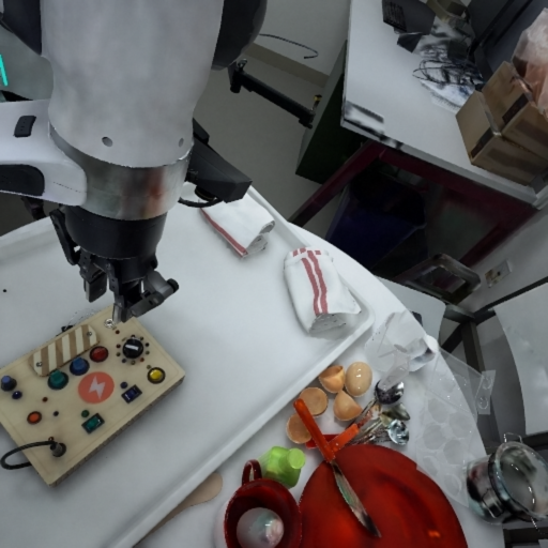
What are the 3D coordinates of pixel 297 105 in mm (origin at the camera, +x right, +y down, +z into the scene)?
(55, -402, 934)

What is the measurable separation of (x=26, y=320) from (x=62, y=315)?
0.148ft

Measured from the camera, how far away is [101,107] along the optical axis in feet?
0.674

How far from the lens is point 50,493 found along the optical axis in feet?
1.453

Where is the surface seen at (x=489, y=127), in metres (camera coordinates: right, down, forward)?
(0.711, -0.482, 1.290)

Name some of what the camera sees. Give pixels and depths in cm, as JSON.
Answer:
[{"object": "ball", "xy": [254, 530], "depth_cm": 44.6}, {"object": "clear plastic packaging", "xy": [453, 377], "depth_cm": 71.4}, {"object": "striped white towel", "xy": [315, 272], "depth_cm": 71.0}, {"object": "folded white towel", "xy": [239, 214], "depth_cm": 74.5}]

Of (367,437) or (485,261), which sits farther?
(485,261)

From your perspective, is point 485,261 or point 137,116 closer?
point 137,116

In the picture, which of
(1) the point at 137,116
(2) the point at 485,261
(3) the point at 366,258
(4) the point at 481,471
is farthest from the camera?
(3) the point at 366,258

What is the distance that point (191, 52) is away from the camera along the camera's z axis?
0.196 m

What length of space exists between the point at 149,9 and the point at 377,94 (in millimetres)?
1422

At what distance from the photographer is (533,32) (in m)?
1.275

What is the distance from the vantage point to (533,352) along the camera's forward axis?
1.093m

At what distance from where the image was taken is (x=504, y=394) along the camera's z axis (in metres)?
1.292

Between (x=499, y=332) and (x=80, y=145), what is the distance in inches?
59.95

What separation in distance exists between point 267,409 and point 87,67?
18.86 inches

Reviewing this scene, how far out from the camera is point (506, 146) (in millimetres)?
1262

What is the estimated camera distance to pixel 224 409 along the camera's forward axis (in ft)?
1.847
